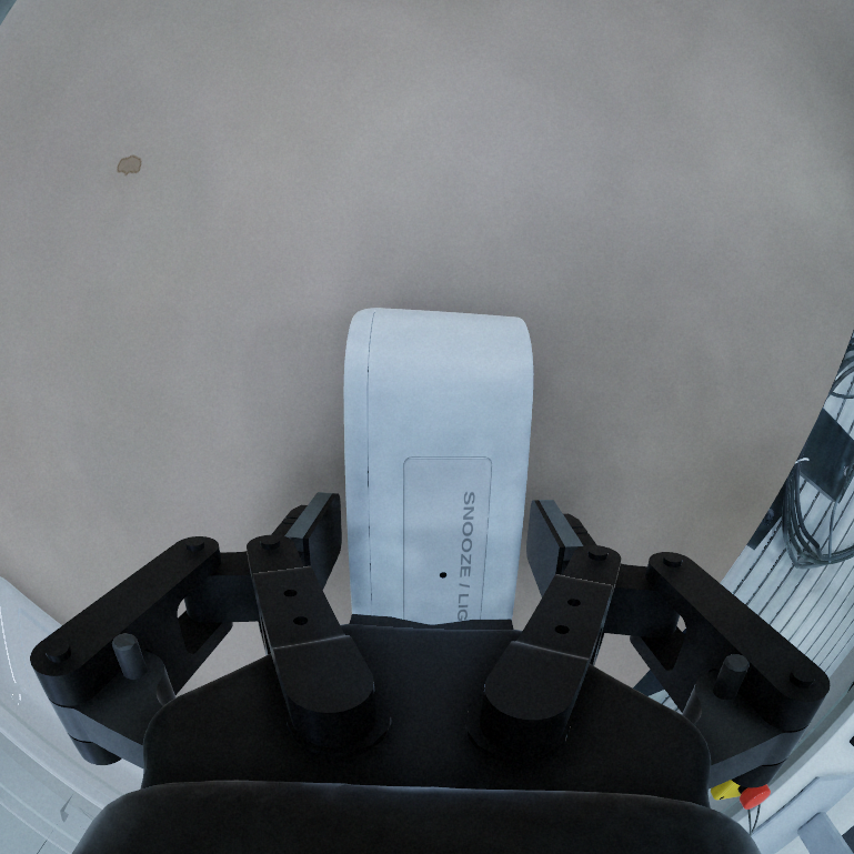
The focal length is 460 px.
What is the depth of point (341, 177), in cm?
16.8
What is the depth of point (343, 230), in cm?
17.1
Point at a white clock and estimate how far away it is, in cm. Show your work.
Pixel: (410, 427)
Endpoints: (345, 465), (527, 465)
Size in the image = 527 - 345 = 182 px
True size ~ 4.5 cm
Depth = focal length * true size / size in the image = 460 * 4.5 / 182 = 11.4 cm
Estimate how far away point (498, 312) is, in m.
0.175
